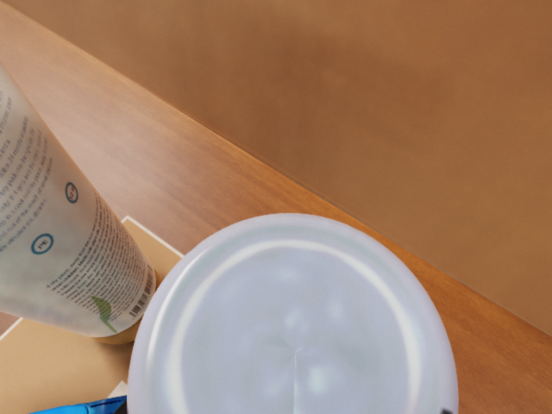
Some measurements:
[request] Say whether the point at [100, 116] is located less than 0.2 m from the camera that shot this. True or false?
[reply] false
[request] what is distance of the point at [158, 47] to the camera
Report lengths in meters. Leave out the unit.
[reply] 0.356
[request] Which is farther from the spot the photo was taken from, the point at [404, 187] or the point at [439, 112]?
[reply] point at [404, 187]
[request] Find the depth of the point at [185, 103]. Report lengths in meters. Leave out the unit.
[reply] 0.406
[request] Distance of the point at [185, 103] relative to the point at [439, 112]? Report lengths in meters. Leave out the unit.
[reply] 0.284
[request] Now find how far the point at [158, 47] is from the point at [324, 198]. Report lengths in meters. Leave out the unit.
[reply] 0.224
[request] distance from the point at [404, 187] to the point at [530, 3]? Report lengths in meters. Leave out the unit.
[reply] 0.147
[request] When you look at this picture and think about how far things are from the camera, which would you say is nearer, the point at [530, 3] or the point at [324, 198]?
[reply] point at [530, 3]
